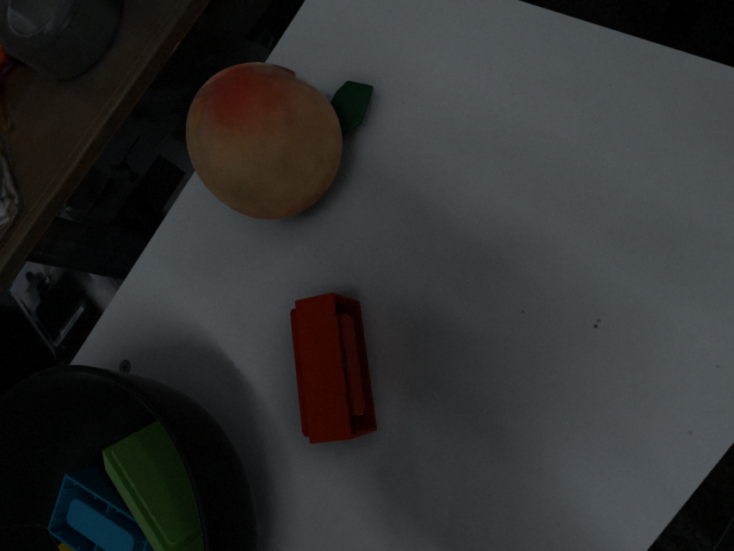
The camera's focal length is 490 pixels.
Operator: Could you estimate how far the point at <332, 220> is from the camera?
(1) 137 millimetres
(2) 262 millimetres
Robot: 2
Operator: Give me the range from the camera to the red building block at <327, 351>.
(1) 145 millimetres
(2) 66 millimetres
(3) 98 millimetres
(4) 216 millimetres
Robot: 4
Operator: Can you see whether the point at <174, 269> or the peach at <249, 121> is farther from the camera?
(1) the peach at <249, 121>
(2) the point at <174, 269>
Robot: 2
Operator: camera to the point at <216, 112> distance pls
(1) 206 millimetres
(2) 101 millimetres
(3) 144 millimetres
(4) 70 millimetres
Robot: 1
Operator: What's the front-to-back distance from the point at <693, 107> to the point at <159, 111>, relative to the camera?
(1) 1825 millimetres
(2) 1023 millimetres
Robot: 2
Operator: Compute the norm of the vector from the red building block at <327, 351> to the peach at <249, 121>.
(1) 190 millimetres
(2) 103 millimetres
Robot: 2
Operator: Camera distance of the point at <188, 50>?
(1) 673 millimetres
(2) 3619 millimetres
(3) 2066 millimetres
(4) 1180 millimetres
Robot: 4
